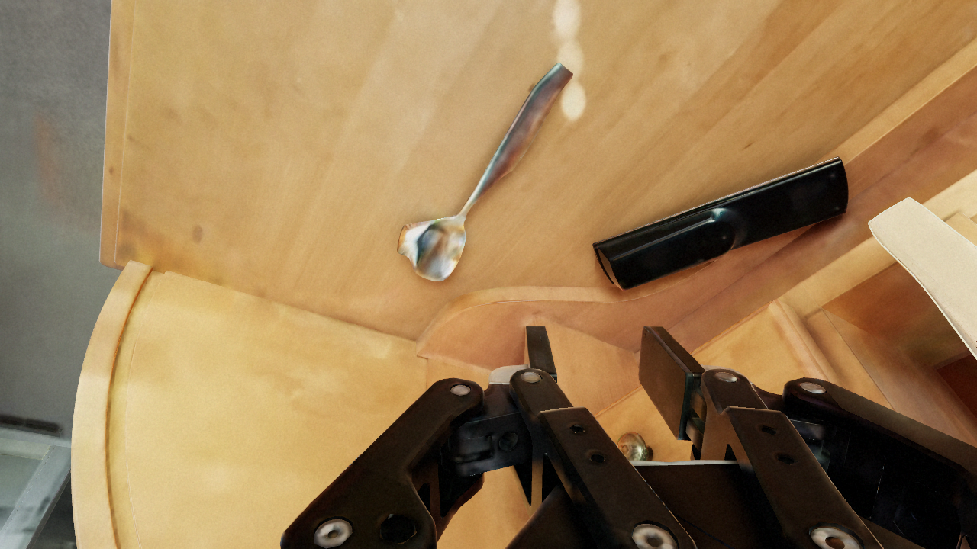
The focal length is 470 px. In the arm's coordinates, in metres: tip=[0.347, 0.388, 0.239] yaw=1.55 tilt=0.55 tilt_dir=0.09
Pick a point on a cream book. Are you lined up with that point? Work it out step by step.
Cream book: pixel (927, 252)
Where the gripper would land: (523, 90)
Error right in the image ≈ 0.129 m
Error up in the image ≈ 0.020 m (measured in the arm's xy plane; from this camera angle, the point appears below the landing spot)
Image right, in the arm's axes = (cos(yaw), sin(yaw)) = (cos(1.55), sin(1.55)) = (0.021, 1.000)
Image up, in the arm's axes = (-sin(yaw), cos(yaw)) = (-1.000, 0.021)
Move = error right * image right + error up * image up = 0.129 * (0.021, 1.000) + 0.020 * (-1.000, 0.021) = (-0.017, 0.129) m
Goal = tip + move = (0.347, 0.388) + (-0.017, 0.129) = (0.330, 0.517) m
Distance to move = sqrt((-0.017)^2 + 0.129^2) = 0.130 m
Lined up (within 0.02 m)? 0.130 >= 0.02, so no
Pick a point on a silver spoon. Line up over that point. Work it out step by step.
Silver spoon: pixel (443, 252)
Where the gripper would land: (523, 90)
Error right in the image ≈ -0.063 m
Error up in the image ≈ -0.142 m
Image right, in the arm's axes = (cos(yaw), sin(yaw)) = (cos(1.55), sin(1.55)) = (0.021, 1.000)
Image up, in the arm's axes = (-sin(yaw), cos(yaw)) = (-1.000, 0.021)
Move = error right * image right + error up * image up = -0.063 * (0.021, 1.000) + (-0.142) * (-1.000, 0.021) = (0.141, -0.066) m
Goal = tip + move = (0.347, 0.388) + (0.141, -0.066) = (0.488, 0.322) m
Distance to move = sqrt(0.141^2 + (-0.066)^2) = 0.156 m
Lined up to begin with (within 0.02 m)? 0.156 >= 0.02, so no
